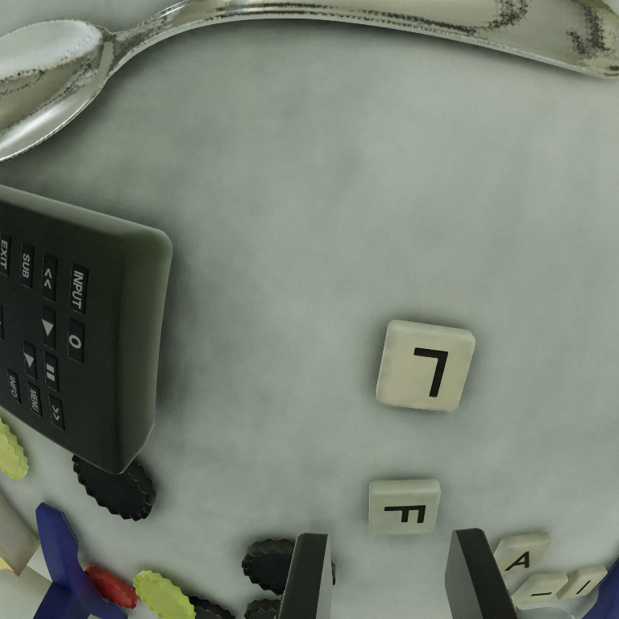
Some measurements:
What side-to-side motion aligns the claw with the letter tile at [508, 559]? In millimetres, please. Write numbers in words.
Right by forty-three millimetres.
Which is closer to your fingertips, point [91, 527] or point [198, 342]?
Point [198, 342].
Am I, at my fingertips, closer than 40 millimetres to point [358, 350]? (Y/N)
N.
